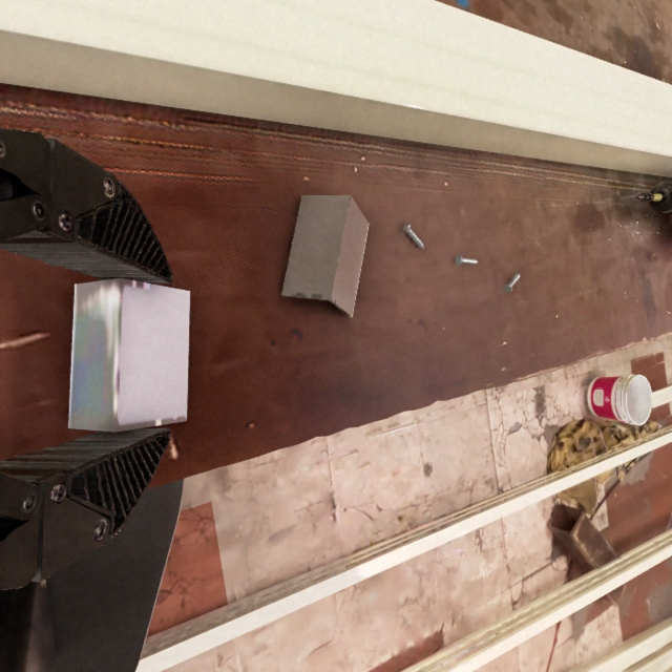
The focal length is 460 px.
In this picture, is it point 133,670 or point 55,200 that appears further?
point 133,670

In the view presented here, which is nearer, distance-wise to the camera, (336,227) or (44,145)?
(44,145)

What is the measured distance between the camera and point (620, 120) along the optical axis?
354mm

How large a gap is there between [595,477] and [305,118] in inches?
75.05

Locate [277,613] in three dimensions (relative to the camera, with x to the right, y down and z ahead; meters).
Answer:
(-0.129, 0.616, 1.018)

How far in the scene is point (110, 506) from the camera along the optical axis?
0.140 m

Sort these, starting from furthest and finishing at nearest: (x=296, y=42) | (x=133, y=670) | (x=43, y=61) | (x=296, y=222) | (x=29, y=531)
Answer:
(x=133, y=670) → (x=296, y=222) → (x=296, y=42) → (x=43, y=61) → (x=29, y=531)

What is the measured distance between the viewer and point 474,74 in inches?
10.71

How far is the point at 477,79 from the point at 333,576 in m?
1.101

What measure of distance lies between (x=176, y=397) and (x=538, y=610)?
5.260 feet

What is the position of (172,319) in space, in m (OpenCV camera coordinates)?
(-0.069, -0.007, 0.195)

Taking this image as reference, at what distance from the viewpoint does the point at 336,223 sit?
0.242 meters

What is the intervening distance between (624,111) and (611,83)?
2.4cm

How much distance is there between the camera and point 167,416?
19.2 cm

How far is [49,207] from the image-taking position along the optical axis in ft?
0.377

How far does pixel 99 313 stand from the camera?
6.91 inches

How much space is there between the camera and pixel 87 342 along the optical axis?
177 millimetres
